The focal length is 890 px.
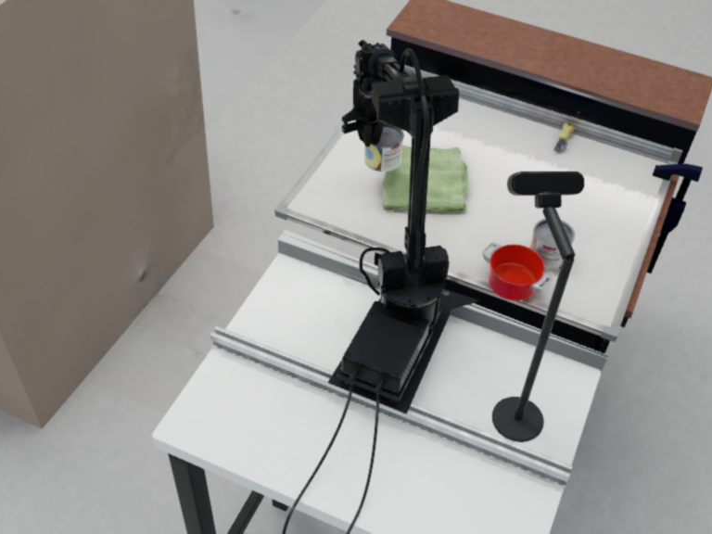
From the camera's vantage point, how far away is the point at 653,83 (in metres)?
1.669

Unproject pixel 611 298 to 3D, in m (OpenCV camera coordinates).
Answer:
(0.413, 0.052, 1.440)

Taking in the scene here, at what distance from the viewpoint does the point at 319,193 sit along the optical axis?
5.177 feet

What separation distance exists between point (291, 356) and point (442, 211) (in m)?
0.409

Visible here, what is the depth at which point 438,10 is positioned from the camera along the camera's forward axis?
1806 millimetres

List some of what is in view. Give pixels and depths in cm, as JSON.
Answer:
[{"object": "grey topped can", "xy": [378, 157], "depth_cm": 150.7}, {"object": "red pot", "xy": [523, 280], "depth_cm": 145.6}]

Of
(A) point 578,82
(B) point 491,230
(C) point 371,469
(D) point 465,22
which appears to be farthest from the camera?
(D) point 465,22

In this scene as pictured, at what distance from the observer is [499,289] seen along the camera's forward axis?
141.9 cm

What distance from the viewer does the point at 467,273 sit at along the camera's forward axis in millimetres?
1464

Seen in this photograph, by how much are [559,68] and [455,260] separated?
475 mm

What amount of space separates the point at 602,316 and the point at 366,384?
41.3cm

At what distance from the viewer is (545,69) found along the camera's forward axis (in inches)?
66.35

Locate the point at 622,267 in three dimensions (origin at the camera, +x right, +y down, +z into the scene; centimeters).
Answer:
(44.6, 0.1, 148.6)

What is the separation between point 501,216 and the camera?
1.556 m

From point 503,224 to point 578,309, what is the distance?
210 millimetres

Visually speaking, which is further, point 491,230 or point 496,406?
point 491,230

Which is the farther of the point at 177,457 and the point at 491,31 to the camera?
the point at 491,31

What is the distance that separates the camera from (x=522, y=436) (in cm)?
128.3
